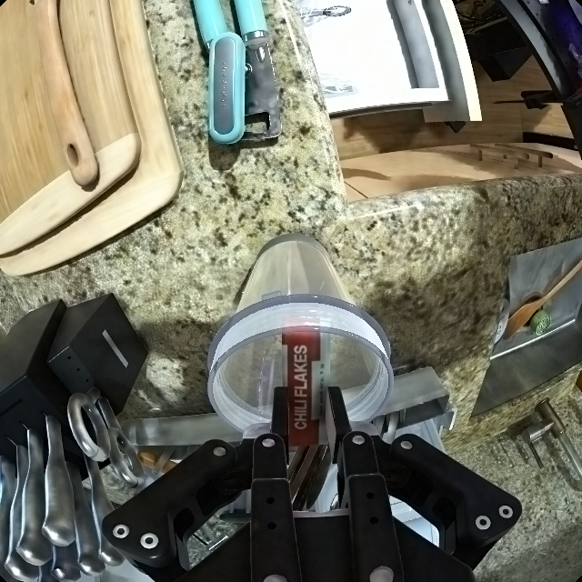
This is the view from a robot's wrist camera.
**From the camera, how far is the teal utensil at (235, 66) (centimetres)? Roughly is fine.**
about 15 cm

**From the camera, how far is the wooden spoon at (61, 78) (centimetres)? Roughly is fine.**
about 12 cm

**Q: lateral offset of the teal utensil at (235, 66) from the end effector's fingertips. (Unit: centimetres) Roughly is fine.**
left 5 cm

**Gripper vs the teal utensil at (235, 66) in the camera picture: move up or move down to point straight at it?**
up

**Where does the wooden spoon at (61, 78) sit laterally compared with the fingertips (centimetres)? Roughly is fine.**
left 19 cm

